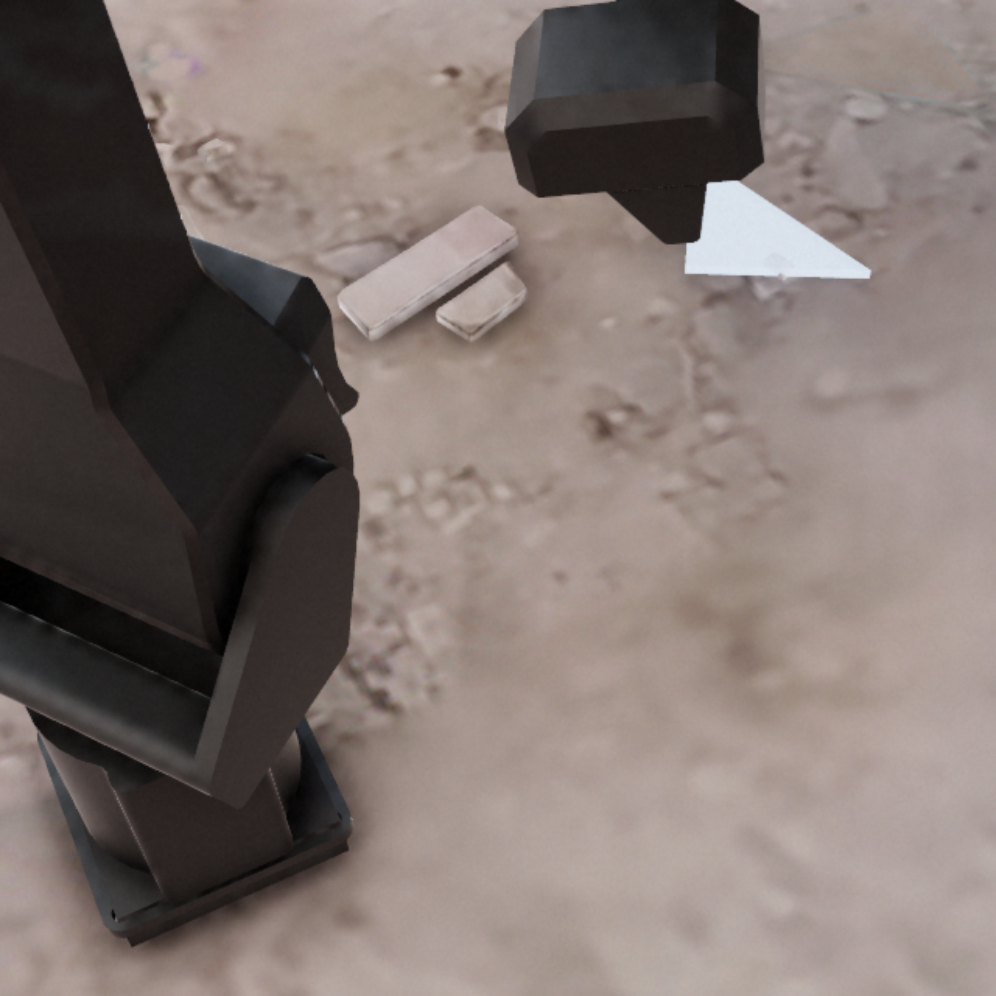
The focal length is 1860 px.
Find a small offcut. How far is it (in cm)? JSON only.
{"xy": [509, 288], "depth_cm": 57.4}
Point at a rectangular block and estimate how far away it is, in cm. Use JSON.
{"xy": [427, 265], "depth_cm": 58.2}
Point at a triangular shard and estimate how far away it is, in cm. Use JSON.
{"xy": [760, 235], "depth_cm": 58.0}
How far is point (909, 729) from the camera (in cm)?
47.7
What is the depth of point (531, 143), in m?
0.453
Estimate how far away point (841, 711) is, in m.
0.482
